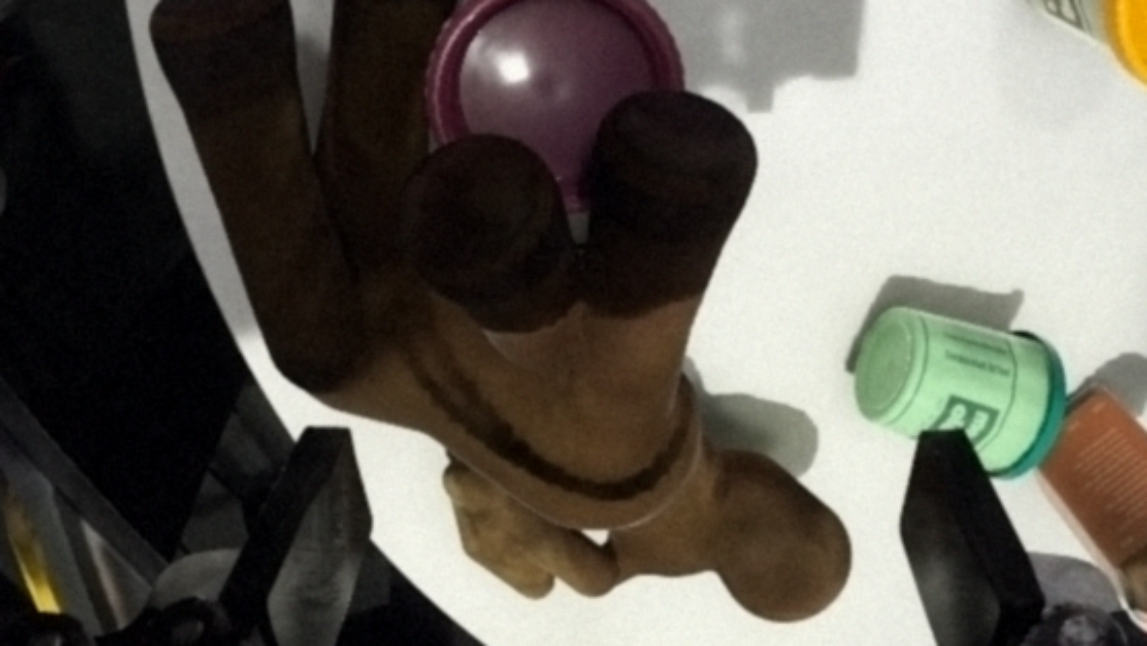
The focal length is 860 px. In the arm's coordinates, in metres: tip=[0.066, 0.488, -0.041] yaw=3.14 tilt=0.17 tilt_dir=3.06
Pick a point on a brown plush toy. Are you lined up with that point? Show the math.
Brown plush toy: at (448, 248)
Where the gripper would land: (609, 325)
Error right in the picture ≈ -0.028 m
Error up in the picture ≈ 0.026 m
Picture right, in the arm's axes = (cos(yaw), sin(yaw)) = (cos(3.14), sin(3.14)) = (-1.000, 0.002)
Picture up, in the arm's axes = (-sin(yaw), cos(yaw)) = (-0.002, -1.000)
Move = error right × picture right + error up × picture up = -0.028 × (-1.000, 0.002) + 0.026 × (-0.002, -1.000) = (0.028, -0.026) m
Goal = tip + move = (0.066, 0.488) + (0.028, -0.026) = (0.094, 0.462) m
Length of the move = √(0.028² + (-0.026)²) = 0.038 m
Lined up (within 0.02 m)? 0.038 ≥ 0.02, so no
